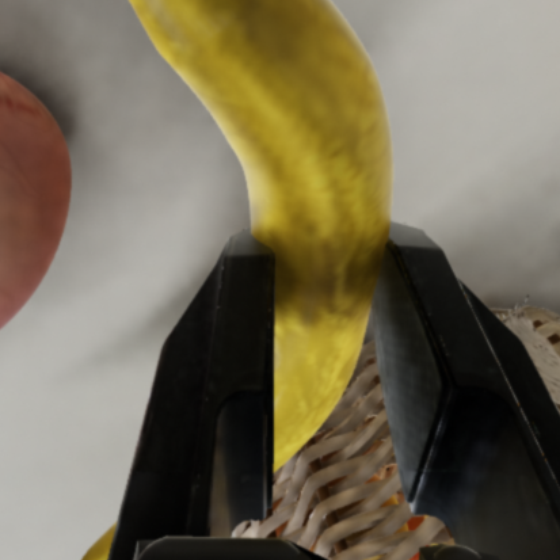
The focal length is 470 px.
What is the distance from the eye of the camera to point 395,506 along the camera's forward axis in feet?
0.49

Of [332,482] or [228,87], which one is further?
[332,482]

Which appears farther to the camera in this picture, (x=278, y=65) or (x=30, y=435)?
(x=30, y=435)

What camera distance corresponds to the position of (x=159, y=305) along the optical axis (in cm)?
15.6

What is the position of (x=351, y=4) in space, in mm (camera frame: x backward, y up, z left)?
(-110, 68, -18)

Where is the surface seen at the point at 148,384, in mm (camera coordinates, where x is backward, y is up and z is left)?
(-178, -38, 49)

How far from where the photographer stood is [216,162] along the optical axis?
0.13m

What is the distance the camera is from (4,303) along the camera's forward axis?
0.08 meters

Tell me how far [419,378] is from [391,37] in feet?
0.31

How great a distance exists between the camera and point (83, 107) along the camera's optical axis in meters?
0.11

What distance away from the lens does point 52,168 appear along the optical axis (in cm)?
8.6

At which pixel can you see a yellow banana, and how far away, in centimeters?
(240,35), 3.5 centimeters

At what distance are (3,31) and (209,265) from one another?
3.25 inches

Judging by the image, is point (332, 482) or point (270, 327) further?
point (332, 482)

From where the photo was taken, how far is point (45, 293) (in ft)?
0.47

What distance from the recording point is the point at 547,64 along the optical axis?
0.13m

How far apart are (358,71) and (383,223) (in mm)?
27

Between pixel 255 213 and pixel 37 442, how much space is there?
6.26 inches
